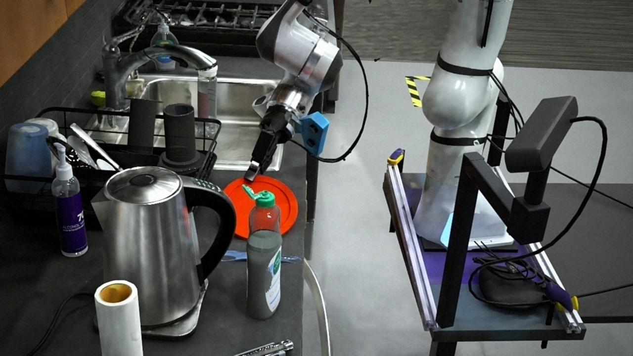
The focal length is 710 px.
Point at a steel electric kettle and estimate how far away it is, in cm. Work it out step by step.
Location: (138, 239)
Edge pixels: (156, 166), (181, 319)
Apparent span = √((181 − 156)² + (319 − 166)²) = 155 px
Actual span ≈ 24.9 cm
Depth = focal length × actual span ÷ apparent span = 710 × 24.9 ÷ 155 = 114.1 cm
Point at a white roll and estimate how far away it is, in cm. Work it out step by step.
Location: (109, 295)
Edge pixels: (97, 321), (139, 317)
Apparent span = √((139 − 97)² + (321 − 317)²) = 42 px
Actual span ≈ 5.2 cm
Depth = focal length × actual span ÷ apparent span = 710 × 5.2 ÷ 42 = 87.9 cm
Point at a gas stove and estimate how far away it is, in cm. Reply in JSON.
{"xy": [239, 10], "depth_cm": 236.5}
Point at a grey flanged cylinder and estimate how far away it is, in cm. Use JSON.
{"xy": [139, 143], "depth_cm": 150.8}
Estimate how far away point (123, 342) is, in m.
0.909
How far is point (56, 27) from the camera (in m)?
0.850
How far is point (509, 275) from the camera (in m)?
1.406
